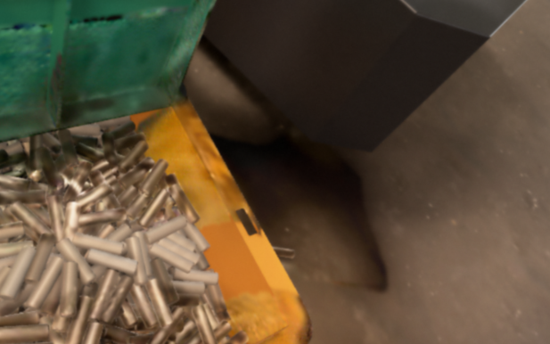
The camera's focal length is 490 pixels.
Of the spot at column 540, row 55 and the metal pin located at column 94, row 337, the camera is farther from the spot at column 540, row 55.
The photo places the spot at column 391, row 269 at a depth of 60.8 cm.
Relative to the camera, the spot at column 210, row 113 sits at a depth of 61.8 cm.
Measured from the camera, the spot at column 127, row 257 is 34.3 cm away.
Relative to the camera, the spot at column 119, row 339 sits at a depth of 32.8 cm.
